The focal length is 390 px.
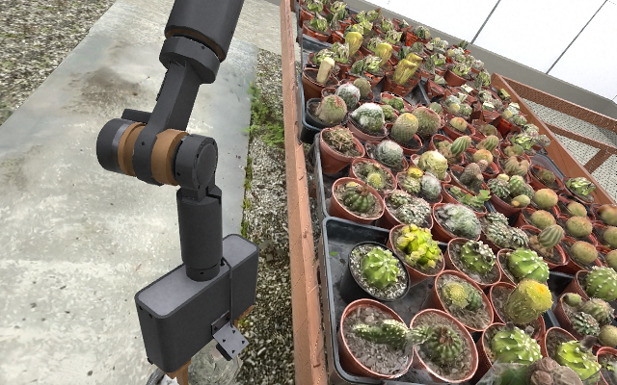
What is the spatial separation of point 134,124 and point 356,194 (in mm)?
394

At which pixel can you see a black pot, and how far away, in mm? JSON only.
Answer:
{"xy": [375, 283], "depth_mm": 555}

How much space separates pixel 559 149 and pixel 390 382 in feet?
4.675

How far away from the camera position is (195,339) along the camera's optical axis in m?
0.421

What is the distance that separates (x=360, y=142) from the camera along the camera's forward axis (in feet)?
2.731

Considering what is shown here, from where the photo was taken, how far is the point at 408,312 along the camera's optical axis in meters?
0.625

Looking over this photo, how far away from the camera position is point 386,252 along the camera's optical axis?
0.571 m

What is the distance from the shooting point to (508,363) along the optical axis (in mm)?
451

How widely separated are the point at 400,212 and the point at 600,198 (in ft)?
3.443

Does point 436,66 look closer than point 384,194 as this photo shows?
No

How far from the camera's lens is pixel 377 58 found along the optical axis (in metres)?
1.162

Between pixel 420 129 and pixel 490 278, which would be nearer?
pixel 490 278

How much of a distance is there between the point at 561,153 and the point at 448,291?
1.250 meters

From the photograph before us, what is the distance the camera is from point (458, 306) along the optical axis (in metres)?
0.564

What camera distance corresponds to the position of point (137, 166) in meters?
0.342

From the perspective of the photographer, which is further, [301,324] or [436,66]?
[436,66]

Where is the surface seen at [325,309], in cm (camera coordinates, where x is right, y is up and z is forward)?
(2.4, -16.8, 56.2)

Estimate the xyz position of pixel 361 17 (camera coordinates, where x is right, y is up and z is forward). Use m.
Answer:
(0.199, 0.663, 1.490)
